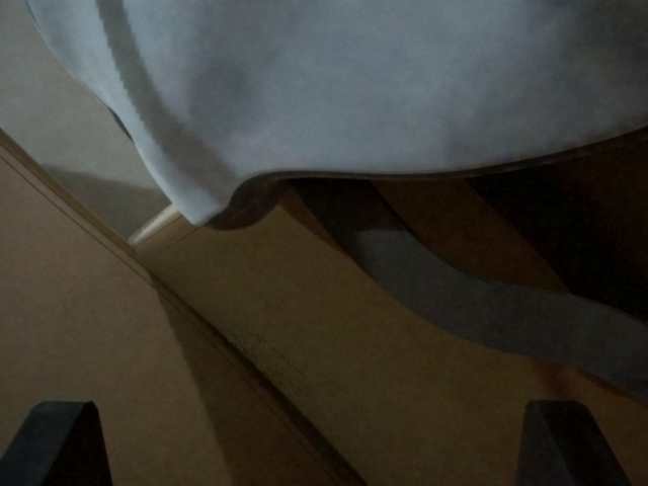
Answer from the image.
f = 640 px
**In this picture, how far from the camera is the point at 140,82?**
Around 8.9 cm.

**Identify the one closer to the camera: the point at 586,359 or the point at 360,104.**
Should be the point at 360,104.

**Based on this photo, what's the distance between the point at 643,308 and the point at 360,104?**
Best guess: 9.5 cm.

